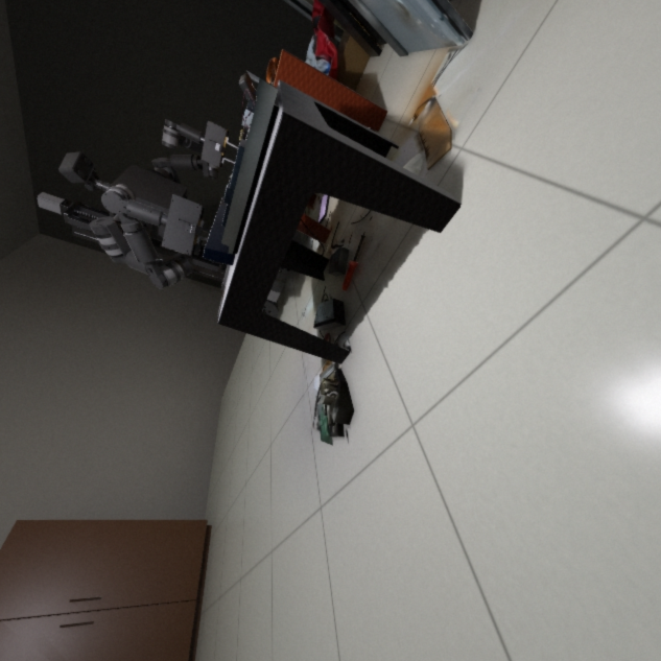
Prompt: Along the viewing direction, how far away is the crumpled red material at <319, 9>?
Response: 142.1 cm

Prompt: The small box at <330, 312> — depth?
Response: 92.2 cm

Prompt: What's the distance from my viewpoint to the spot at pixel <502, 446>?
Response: 37.7 cm

